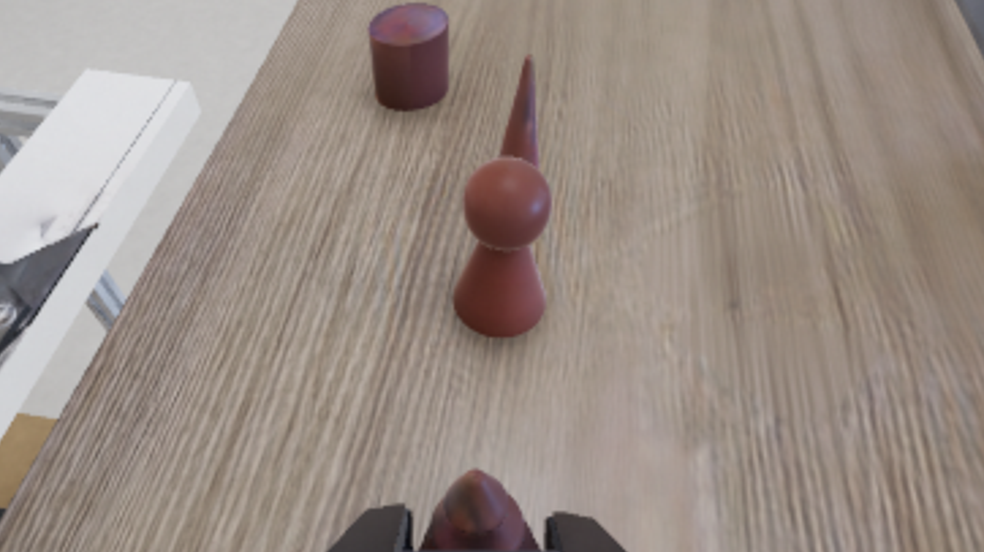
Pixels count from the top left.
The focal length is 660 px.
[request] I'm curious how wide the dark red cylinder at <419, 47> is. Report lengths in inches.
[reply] 1.5
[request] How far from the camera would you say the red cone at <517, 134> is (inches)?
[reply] 10.7
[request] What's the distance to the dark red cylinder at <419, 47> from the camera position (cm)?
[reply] 31.8
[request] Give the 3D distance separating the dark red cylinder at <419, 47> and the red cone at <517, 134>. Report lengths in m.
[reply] 0.084
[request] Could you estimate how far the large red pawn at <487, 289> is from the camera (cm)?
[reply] 25.1
